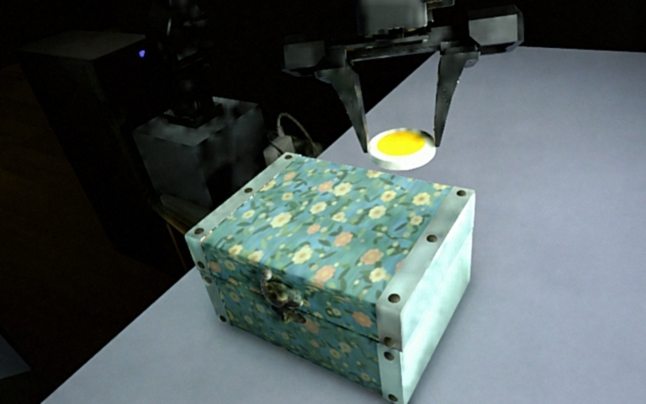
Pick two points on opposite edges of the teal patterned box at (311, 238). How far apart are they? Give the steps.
Real size ≈ 18.0 cm
Opposite edges: (228, 199), (456, 307)
Apparent size = √((456 - 228)² + (307 - 199)²) = 252 px
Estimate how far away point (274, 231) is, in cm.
31.6
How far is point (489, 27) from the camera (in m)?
0.347
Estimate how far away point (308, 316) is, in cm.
29.8
